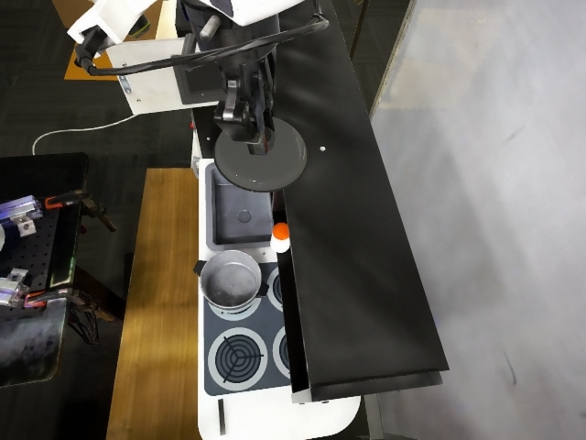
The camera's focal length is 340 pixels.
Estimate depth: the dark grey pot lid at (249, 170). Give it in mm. ~398 millimetres
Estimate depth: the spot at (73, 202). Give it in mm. ~893 millimetres
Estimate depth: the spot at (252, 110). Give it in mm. ~345 millimetres
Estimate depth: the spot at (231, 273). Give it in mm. ~755 millimetres
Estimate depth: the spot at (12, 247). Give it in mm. ~806 millimetres
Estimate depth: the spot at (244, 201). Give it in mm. ~934 millimetres
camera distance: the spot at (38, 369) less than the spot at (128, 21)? nope
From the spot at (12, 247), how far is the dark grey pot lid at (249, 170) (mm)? ~750 millimetres
